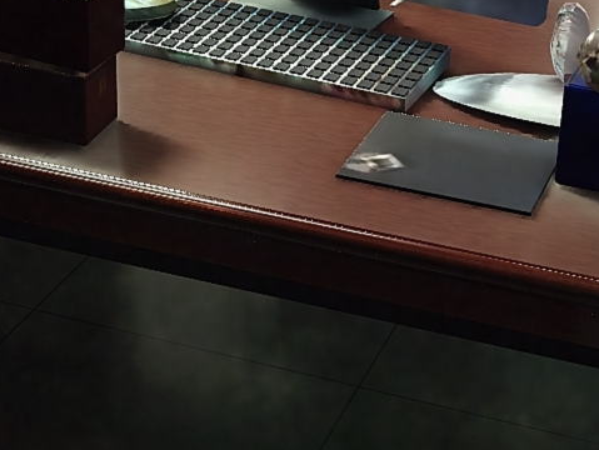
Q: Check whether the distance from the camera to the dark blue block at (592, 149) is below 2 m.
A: Yep
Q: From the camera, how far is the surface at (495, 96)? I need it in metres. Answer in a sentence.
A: From where the picture was taken, the surface at (495, 96) is about 1.63 m away.
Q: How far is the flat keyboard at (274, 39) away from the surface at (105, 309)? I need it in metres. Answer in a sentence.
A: The actual distance between the flat keyboard at (274, 39) and the surface at (105, 309) is close to 1.09 m.
